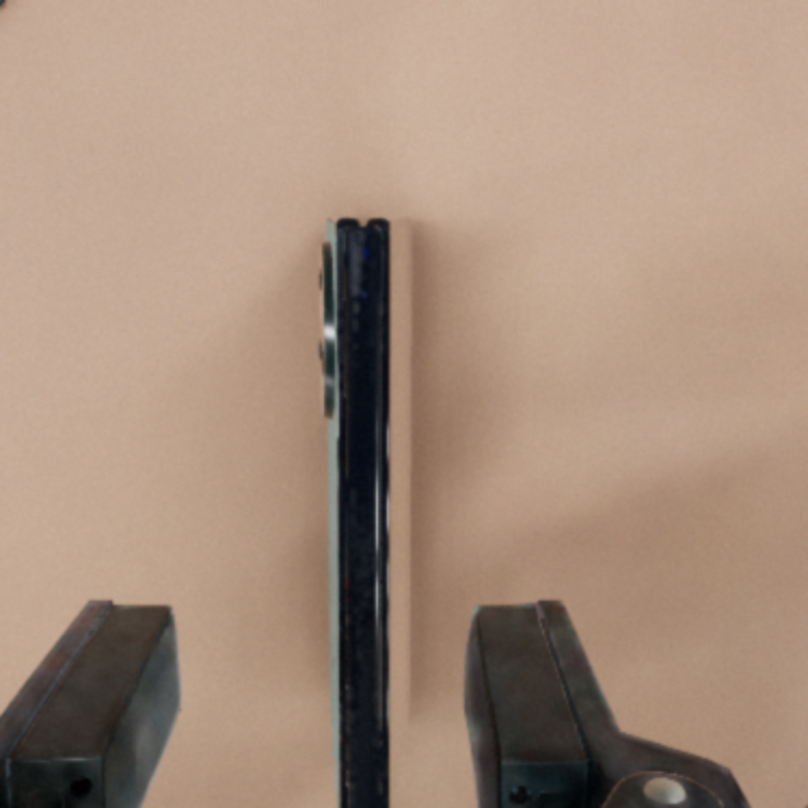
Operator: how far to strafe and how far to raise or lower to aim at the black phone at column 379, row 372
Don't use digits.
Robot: One centimetre right and four centimetres up
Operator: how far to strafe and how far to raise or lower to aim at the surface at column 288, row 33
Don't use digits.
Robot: Two centimetres left and thirteen centimetres up
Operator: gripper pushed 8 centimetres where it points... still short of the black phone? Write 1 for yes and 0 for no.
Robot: 0
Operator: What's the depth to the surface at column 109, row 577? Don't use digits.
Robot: Twenty-nine centimetres
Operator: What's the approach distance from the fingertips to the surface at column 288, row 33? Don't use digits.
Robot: Twelve centimetres
